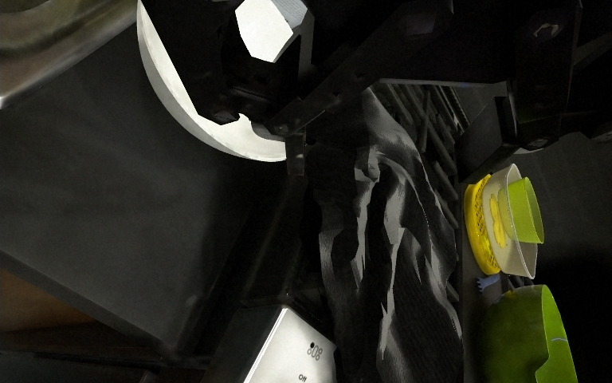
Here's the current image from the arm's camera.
1. depth of the spot at pixel (107, 157)
0.253 meters
2. depth of the blue fork @ (493, 278)
0.592 meters
3. depth of the stove grate @ (445, 188)
0.538 meters
4. depth of the plastic container @ (499, 219)
0.518 meters
5. depth of the spot at pixel (321, 361)
0.257 meters
